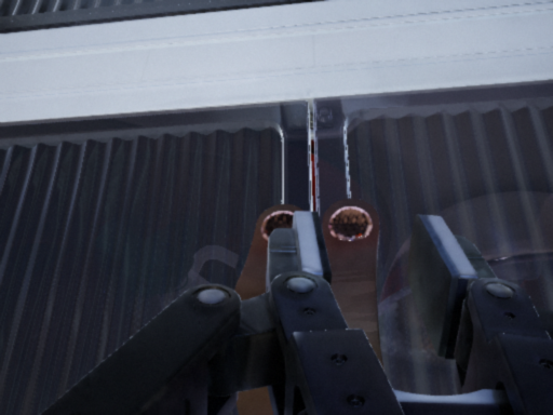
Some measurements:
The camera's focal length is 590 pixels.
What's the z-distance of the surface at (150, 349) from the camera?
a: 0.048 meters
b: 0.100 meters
b

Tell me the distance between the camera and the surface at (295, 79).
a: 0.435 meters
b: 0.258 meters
b

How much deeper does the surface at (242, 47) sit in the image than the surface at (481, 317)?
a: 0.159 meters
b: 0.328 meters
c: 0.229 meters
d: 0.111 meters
a

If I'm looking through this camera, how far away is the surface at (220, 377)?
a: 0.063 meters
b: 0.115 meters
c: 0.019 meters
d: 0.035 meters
b

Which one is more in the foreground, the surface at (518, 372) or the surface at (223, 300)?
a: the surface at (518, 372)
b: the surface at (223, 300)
a

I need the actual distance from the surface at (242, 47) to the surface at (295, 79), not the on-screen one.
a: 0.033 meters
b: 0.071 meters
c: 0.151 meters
a

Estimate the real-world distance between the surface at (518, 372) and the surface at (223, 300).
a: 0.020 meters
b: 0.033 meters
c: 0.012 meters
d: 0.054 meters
d

